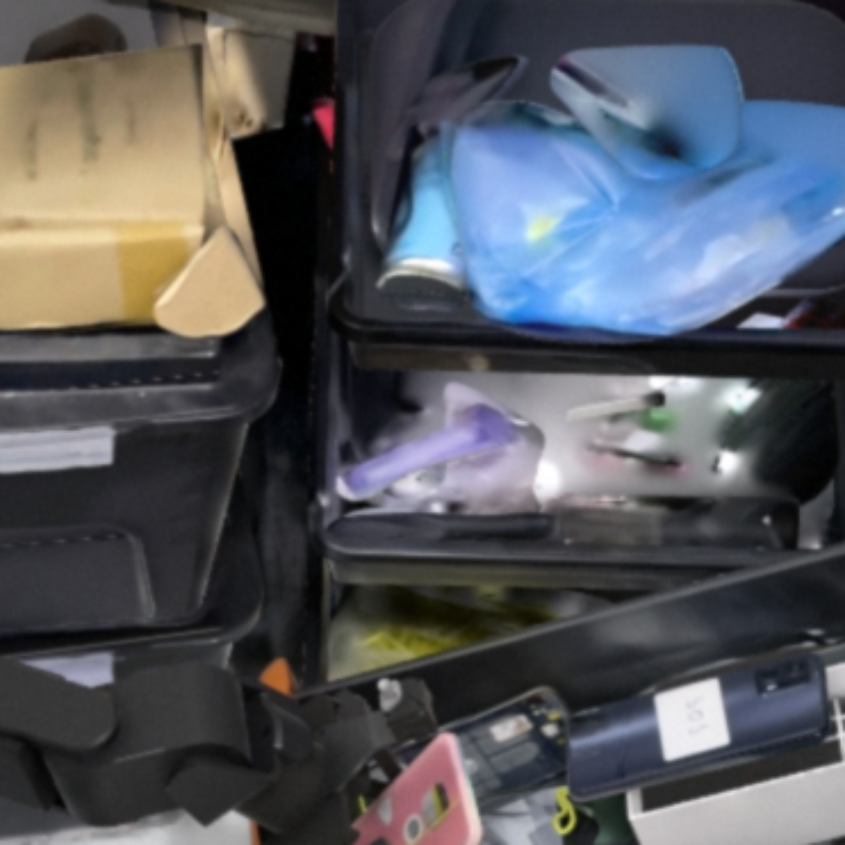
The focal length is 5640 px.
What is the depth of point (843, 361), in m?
3.472
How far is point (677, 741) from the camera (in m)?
3.497
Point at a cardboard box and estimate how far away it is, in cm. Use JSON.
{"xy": [26, 183], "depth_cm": 340.4}
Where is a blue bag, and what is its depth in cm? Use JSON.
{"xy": [718, 249], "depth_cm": 342.5}
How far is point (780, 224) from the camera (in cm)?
343.2
